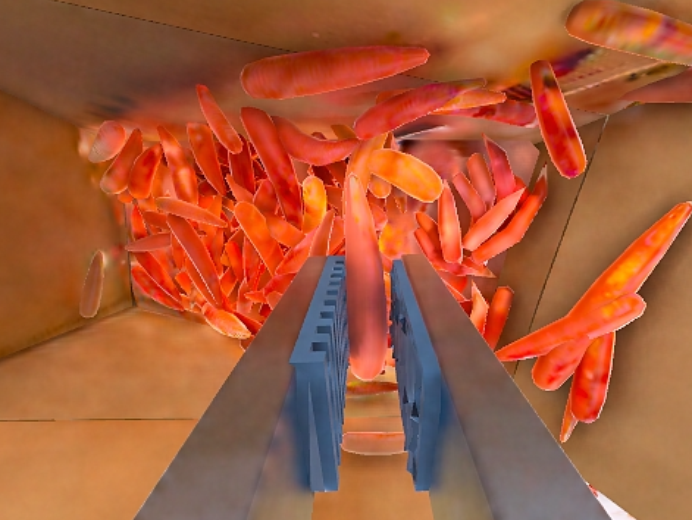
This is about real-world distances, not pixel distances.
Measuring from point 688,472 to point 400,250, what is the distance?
0.141 m

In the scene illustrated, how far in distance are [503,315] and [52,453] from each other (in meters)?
0.188

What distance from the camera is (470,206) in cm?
14.5

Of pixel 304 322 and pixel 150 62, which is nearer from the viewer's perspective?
pixel 304 322

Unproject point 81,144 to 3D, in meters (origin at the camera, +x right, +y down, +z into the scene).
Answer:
(-0.173, -0.071, 0.229)

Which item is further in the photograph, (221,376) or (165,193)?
(165,193)

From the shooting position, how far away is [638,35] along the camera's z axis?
6.5 centimetres

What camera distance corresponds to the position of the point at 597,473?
0.294 feet

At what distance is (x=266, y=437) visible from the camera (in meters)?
0.024

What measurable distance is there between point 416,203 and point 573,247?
0.080m

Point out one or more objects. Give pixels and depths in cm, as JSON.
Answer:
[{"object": "red chili", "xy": [370, 325], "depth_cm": 6.8}]

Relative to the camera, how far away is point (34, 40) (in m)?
0.123

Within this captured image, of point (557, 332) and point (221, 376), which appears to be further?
point (221, 376)

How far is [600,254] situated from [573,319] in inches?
1.24

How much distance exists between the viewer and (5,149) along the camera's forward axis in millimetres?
178

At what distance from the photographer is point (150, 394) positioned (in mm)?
139

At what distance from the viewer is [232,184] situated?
0.558ft

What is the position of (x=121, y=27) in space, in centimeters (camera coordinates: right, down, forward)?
(-6.5, -6.7, 10.6)
